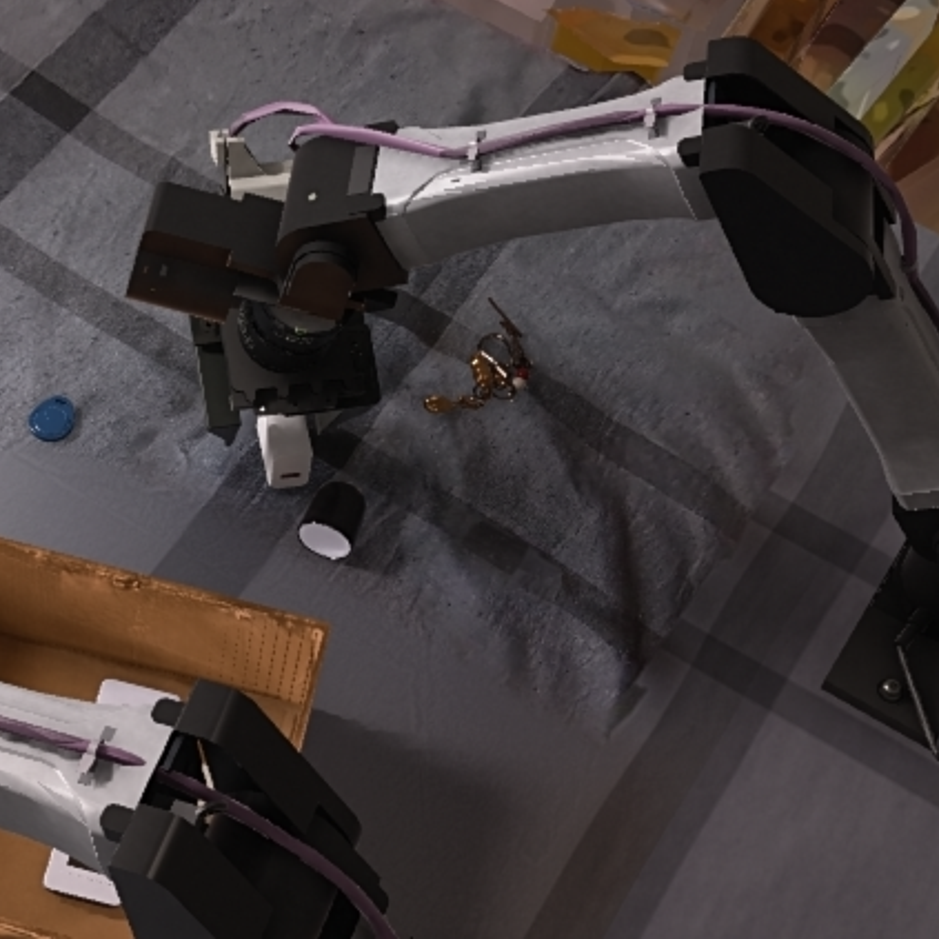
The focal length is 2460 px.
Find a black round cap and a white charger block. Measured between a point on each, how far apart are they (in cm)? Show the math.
Black round cap: pixel (322, 520), depth ≈ 151.1 cm
White charger block: pixel (291, 453), depth ≈ 153.6 cm
Gap in the image plane ≈ 4.4 cm
Depth gap = 153.6 - 151.1 = 2.5 cm
Distance = sqrt(gap in the image plane^2 + depth gap^2) = sqrt(4.4^2 + 2.5^2) = 5.1 cm
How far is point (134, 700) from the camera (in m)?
1.438
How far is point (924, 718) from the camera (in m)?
1.461
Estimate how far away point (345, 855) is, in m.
1.045
